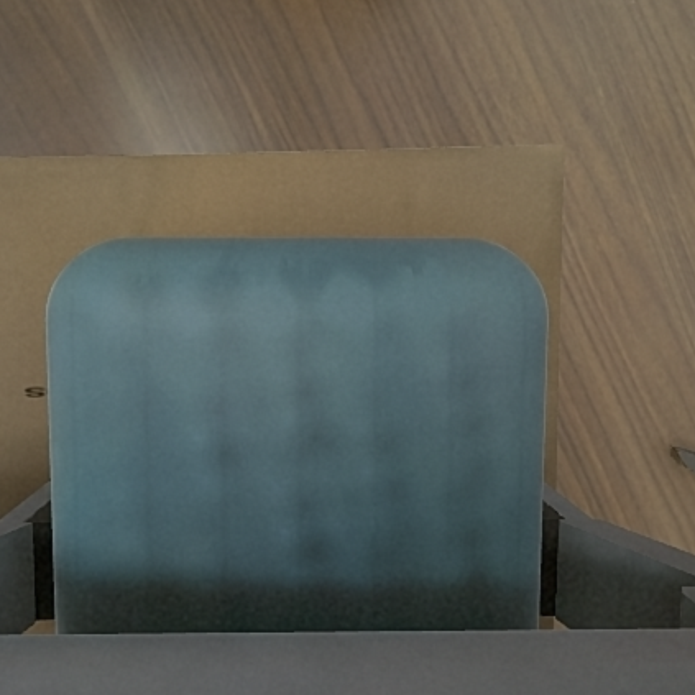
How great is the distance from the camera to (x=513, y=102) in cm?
18.4

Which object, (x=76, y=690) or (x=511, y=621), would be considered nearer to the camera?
(x=76, y=690)

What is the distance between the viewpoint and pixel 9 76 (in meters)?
0.144

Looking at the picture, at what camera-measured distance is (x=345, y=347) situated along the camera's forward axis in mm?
49

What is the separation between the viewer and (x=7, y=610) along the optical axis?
6.2 centimetres

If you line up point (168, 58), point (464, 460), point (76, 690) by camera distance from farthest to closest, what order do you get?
1. point (168, 58)
2. point (464, 460)
3. point (76, 690)

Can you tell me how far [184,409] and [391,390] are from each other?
2.6 centimetres

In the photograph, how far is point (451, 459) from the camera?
2.08 inches

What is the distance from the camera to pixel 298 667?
35mm

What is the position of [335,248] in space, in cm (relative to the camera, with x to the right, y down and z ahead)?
(-0.2, -1.4, 5.1)

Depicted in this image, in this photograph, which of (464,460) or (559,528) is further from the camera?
(559,528)

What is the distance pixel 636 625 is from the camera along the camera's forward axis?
7.0 cm

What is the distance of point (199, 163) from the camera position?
0.089 m

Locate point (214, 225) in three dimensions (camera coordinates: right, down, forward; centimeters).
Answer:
(-3.4, -3.1, 9.2)

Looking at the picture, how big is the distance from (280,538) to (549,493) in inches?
2.35

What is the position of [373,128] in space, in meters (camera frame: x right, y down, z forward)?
(0.011, -0.103, 0.175)

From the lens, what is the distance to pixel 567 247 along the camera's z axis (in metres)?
0.200

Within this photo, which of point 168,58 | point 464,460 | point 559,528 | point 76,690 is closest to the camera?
point 76,690

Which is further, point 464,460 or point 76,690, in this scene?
point 464,460

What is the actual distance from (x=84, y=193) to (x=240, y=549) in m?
0.090

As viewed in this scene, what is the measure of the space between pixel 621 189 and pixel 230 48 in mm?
197

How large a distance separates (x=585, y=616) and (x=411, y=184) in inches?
3.61

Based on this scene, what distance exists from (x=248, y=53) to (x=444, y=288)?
17.7cm
